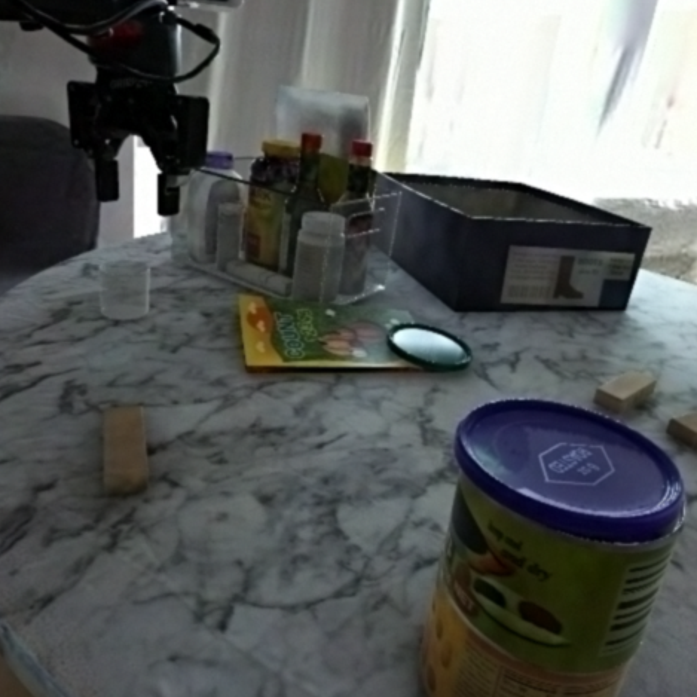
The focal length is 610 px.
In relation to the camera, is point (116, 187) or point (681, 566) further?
point (116, 187)

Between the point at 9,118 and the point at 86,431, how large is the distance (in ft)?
4.529

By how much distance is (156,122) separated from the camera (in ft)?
1.657

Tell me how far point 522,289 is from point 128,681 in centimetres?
60.3

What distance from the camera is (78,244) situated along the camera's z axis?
1575 mm

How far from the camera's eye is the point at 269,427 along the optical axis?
461mm

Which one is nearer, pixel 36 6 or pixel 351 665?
pixel 351 665

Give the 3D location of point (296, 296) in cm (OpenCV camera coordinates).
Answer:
(-5.8, -5.9, 67.8)

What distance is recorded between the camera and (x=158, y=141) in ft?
1.650

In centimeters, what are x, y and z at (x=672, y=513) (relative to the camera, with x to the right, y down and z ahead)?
(11.3, 5.7, 21.6)

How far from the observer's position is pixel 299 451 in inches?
17.26

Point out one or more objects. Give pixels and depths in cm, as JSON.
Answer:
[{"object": "blue lid", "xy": [532, 456], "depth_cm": 24.4}, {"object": "book", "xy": [271, 330], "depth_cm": 59.3}, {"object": "dark open box", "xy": [471, 219], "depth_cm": 68.4}, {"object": "measuring cup", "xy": [130, 280], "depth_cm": 58.3}, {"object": "can", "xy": [528, 592], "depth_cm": 22.3}]

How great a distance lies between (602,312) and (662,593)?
0.506 meters

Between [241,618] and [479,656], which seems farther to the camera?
[241,618]

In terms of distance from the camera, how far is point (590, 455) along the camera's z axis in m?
0.249

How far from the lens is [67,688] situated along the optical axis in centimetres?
26.7

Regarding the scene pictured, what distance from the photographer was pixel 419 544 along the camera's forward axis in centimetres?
36.8

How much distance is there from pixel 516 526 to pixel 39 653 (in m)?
0.215
